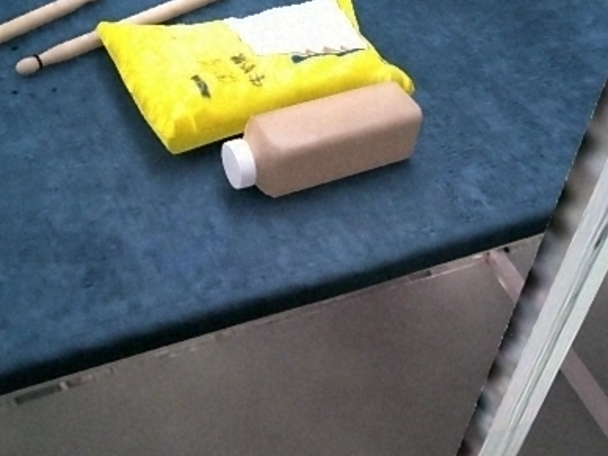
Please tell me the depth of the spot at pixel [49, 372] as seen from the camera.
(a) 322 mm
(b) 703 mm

(b)

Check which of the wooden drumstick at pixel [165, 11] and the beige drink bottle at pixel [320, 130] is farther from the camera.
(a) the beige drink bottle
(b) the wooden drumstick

(b)

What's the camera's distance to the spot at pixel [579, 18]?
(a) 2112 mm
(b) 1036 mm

(b)

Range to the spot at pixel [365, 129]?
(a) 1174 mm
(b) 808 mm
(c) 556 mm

(b)

